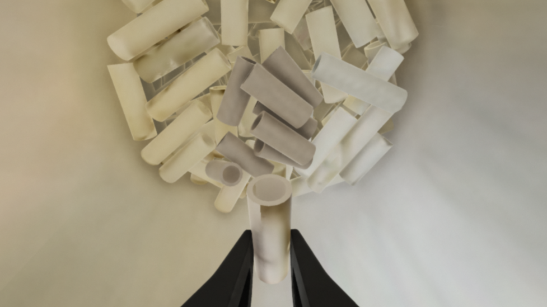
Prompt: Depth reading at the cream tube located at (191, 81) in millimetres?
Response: 164 millimetres

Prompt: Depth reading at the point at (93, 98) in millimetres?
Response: 162 millimetres

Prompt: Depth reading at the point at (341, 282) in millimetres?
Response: 164 millimetres

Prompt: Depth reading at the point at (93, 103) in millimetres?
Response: 162 millimetres

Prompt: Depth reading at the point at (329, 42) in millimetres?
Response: 153 millimetres

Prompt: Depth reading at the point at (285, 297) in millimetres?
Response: 166 millimetres

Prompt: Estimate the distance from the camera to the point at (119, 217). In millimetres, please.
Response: 160 millimetres

